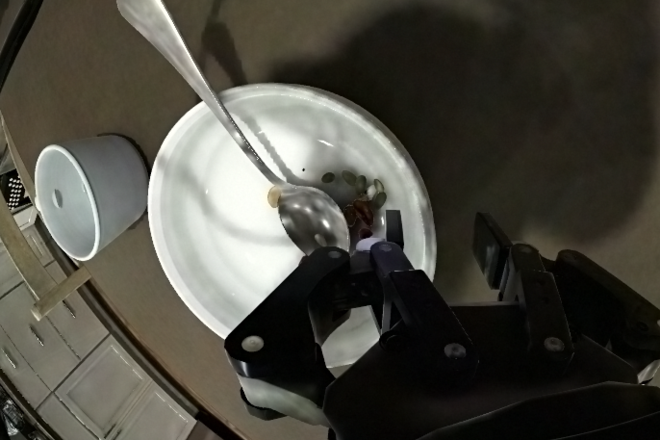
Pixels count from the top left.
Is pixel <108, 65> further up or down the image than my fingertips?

Pixel <108, 65> is further up in the image.

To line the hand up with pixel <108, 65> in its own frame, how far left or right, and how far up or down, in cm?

To center pixel <108, 65> on the tool axis, the gripper moves 25.5cm to the left and 10.6cm up.

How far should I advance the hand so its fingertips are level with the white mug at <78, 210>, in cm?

4.9cm forward.

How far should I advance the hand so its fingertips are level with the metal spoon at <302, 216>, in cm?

4.0cm forward.

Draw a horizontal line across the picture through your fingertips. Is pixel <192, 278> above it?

No.

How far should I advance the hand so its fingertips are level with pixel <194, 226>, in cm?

3.1cm forward.

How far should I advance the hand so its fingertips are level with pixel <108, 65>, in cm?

8.8cm forward.

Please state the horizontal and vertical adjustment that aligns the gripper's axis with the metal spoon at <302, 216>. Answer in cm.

Shift 7.6cm to the left and 1.2cm down.

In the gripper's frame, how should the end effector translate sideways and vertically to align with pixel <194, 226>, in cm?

The gripper should go 15.0cm to the left and 1.6cm down.

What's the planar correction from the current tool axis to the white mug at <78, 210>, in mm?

You'd move 288mm to the left and 10mm down.

